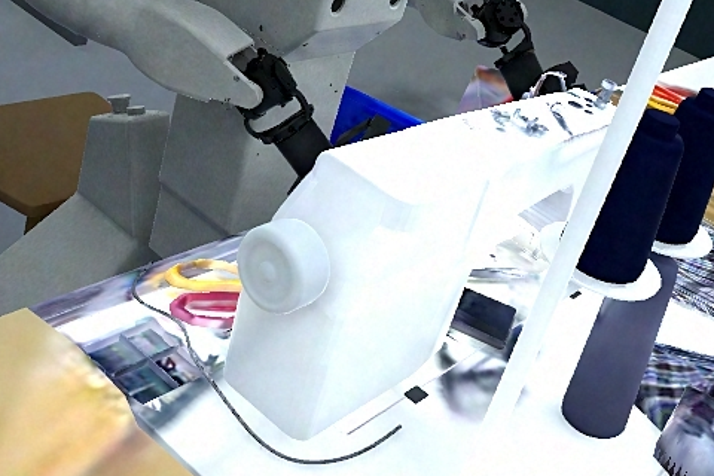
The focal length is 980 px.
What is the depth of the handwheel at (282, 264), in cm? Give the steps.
Actual size: about 7.9 cm
Opposite edges: (262, 224), (303, 306)
Size in pixels = sqrt((303 - 262)^2 + (306 - 224)^2) = 92 px
Distance from the camera = focal length * actual size / size in pixels = 980 * 7.9 / 92 = 84.2 cm
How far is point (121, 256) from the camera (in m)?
1.579
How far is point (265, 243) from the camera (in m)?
0.853
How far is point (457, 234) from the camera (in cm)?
100.0
